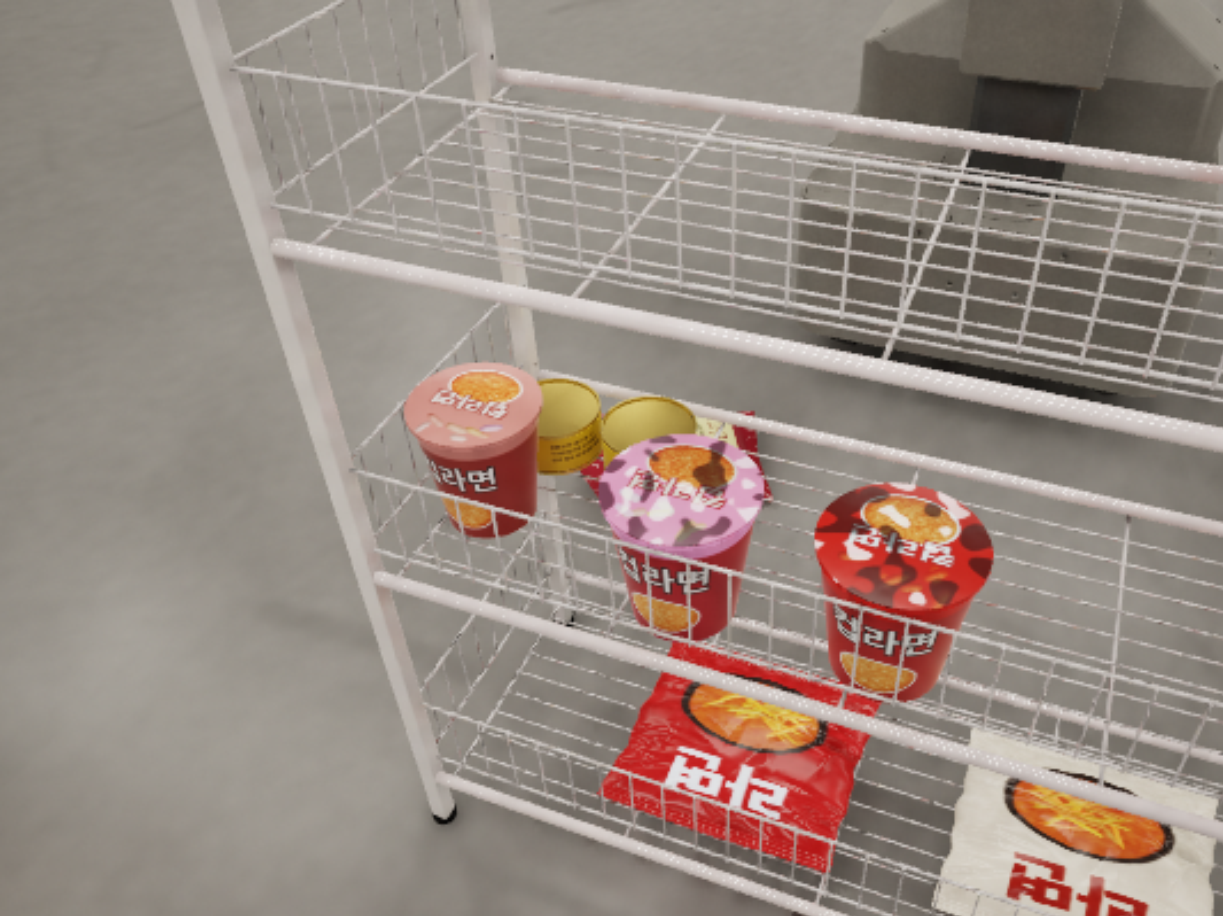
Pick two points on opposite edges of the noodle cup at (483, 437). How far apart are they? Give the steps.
Real size ≈ 8.8 cm
Opposite edges: (411, 432), (538, 441)
Size in pixels = √((538 - 411)² + (441 - 432)²) = 127 px
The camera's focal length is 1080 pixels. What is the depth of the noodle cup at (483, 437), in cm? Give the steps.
Distance = focal length · real size / size in pixels = 1080 · 8.8 / 127 = 74.8 cm
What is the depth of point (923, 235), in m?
1.32
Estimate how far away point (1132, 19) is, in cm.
136.4
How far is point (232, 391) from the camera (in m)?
1.48
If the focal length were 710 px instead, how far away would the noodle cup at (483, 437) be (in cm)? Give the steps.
Distance = focal length · real size / size in pixels = 710 · 8.8 / 127 = 49.2 cm
